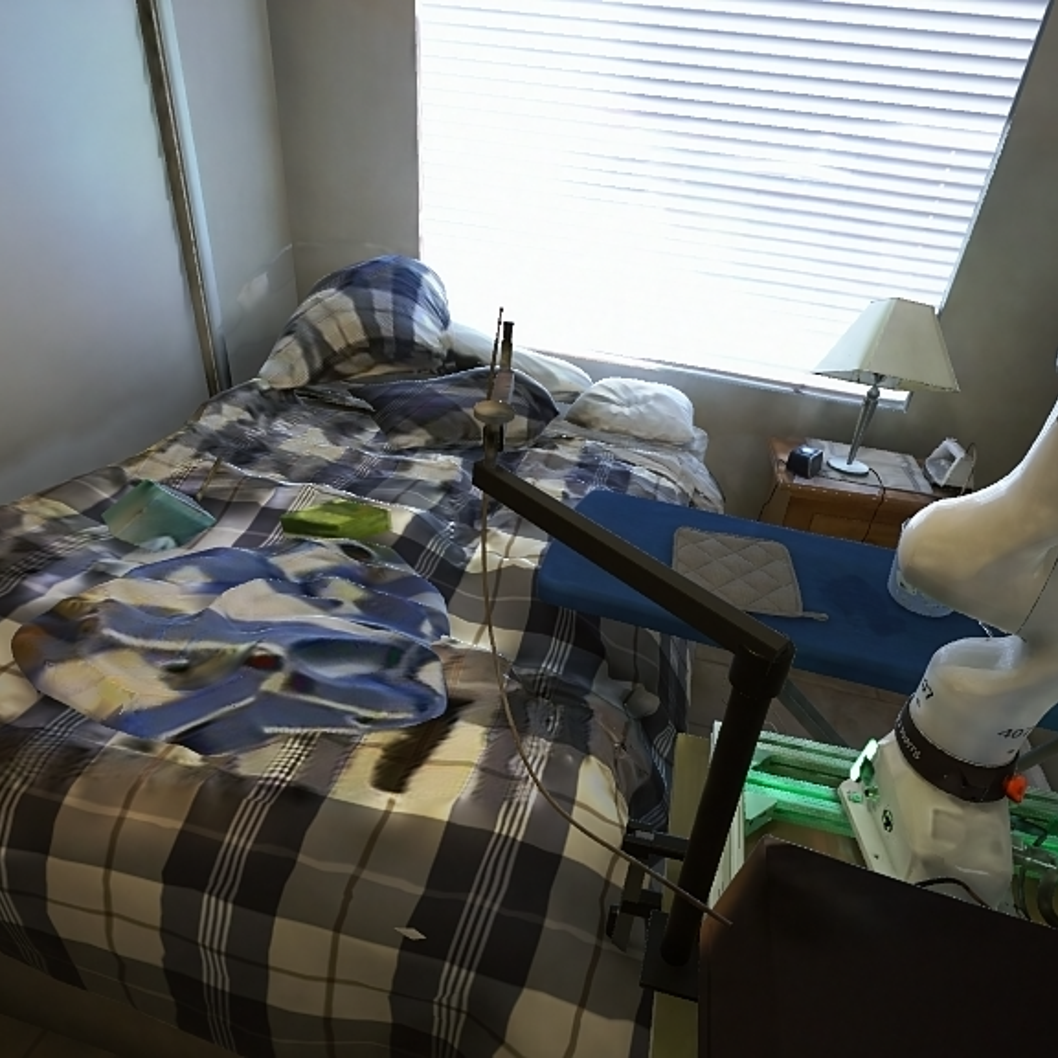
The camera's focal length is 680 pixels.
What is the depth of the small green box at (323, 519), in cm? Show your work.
True size ≈ 20.8 cm
Edge pixels: (279, 519), (390, 519)
Apparent size = 390 − 279 = 111 px
Depth = focal length × true size / apparent size = 680 × 20.8 / 111 = 127.4 cm
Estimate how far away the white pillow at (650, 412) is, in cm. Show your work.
True size ≈ 36.3 cm
Edge pixels: (578, 397), (692, 421)
Apparent size = √((692 − 578)² + (421 − 397)²) = 116 px
Depth = focal length × true size / apparent size = 680 × 36.3 / 116 = 212.8 cm
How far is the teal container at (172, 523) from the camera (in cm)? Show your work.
True size ≈ 13.2 cm
Edge pixels: (161, 485), (179, 547)
Apparent size = √((179 − 161)² + (547 − 485)²) = 65 px
Depth = focal length × true size / apparent size = 680 × 13.2 / 65 = 138.1 cm
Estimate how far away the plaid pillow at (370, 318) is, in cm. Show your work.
True size ≈ 52.6 cm
Edge pixels: (283, 327), (449, 311)
Apparent size = √((449 − 283)² + (327 − 311)²) = 167 px
Depth = focal length × true size / apparent size = 680 × 52.6 / 167 = 214.2 cm
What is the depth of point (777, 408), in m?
2.460
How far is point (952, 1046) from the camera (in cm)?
46.4
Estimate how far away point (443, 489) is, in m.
1.656
